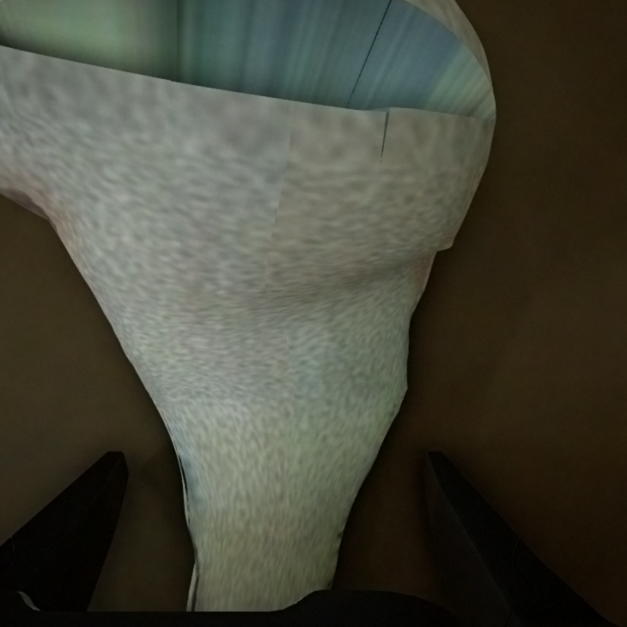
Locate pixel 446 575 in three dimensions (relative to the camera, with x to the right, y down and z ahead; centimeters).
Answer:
(3.4, 6.6, 12.6)

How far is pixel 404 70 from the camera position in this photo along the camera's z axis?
108 millimetres

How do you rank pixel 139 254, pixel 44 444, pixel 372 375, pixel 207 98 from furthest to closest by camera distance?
pixel 44 444, pixel 372 375, pixel 139 254, pixel 207 98

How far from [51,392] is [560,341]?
0.520 feet

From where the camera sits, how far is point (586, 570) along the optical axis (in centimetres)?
14.9

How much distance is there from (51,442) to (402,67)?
14.0cm

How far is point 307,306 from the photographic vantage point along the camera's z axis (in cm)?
11.6

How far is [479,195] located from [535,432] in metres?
0.077

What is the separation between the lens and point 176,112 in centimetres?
8.3

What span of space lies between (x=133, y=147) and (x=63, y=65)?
16 millimetres

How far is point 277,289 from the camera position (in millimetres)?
109

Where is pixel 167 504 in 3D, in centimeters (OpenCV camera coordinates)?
(-4.3, 5.7, 14.7)

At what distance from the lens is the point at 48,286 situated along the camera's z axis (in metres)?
0.158

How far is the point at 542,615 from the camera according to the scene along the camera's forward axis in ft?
0.300

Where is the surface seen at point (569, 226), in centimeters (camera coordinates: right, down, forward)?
(8.3, -2.8, 16.4)

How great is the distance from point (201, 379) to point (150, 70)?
2.72 inches

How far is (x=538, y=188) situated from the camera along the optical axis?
0.544ft

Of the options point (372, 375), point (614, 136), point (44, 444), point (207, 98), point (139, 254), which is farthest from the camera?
point (614, 136)

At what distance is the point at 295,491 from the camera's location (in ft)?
0.396

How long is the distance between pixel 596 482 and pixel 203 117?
0.495ft

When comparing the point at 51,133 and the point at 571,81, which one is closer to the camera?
the point at 51,133

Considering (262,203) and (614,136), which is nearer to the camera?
(262,203)

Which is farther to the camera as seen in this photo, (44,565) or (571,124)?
(571,124)
